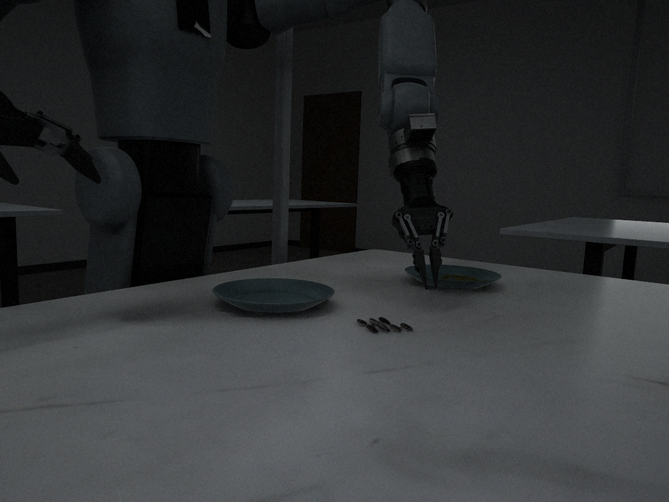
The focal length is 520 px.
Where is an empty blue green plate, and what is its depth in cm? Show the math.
Position in the image: (249, 295)
Endpoints: (216, 295), (332, 295)
Apparent size = 332 - 216 = 116 px
Real size ≈ 17.0 cm
Depth = focal length * real size / apparent size = 520 * 17.0 / 116 = 76.2 cm
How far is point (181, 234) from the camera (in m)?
0.982
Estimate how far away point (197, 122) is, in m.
0.951
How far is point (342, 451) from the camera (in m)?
0.366
